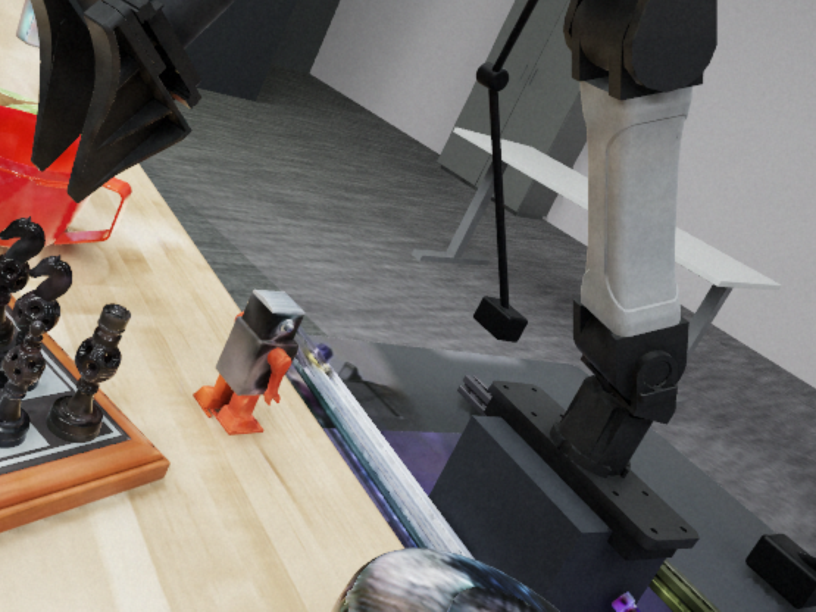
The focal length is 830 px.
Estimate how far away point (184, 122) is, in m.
0.490
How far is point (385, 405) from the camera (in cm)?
98.8
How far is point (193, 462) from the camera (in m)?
0.520
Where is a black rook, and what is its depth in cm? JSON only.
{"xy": [100, 367], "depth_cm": 45.0}
